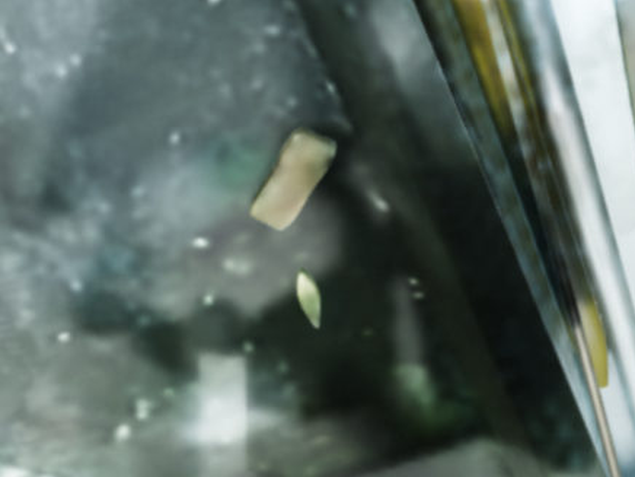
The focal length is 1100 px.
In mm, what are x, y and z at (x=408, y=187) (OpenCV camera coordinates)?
(17, -9, 202)

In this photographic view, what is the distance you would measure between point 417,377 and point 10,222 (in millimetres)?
89

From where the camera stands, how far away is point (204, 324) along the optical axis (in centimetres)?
22.5

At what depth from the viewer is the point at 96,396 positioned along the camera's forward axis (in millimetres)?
232

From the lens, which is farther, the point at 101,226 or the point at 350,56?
the point at 101,226

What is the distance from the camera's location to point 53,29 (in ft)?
0.644

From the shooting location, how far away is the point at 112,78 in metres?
0.201

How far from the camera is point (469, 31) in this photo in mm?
196

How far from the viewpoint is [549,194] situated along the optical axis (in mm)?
211

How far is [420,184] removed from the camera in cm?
19.8

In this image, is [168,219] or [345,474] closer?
[168,219]

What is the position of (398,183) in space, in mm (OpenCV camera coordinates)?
(15, -10, 204)

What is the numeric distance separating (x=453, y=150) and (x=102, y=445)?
103mm

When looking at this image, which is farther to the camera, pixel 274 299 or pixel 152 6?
pixel 274 299

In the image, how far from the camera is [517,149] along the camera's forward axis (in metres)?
0.207

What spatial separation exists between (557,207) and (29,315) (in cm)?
10.7

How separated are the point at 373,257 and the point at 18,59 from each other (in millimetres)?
78
